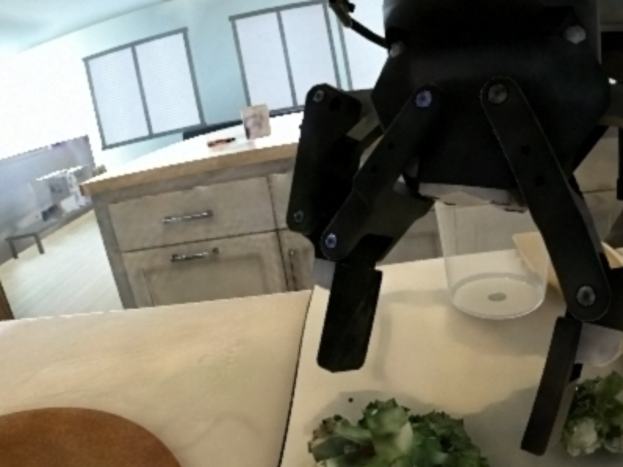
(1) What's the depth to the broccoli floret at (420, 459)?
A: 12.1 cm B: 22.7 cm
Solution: A
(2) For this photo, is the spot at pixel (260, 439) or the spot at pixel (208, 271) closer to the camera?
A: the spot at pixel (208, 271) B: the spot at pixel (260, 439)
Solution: B
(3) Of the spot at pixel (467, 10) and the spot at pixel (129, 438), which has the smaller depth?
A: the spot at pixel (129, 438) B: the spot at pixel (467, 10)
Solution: B
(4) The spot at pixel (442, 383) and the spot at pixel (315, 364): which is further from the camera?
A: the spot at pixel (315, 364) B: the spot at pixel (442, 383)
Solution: A
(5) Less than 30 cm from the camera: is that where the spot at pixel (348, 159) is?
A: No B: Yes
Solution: B
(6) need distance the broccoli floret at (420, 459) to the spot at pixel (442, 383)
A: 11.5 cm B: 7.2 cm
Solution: B
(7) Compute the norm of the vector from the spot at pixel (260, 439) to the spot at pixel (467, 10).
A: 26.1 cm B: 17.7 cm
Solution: B
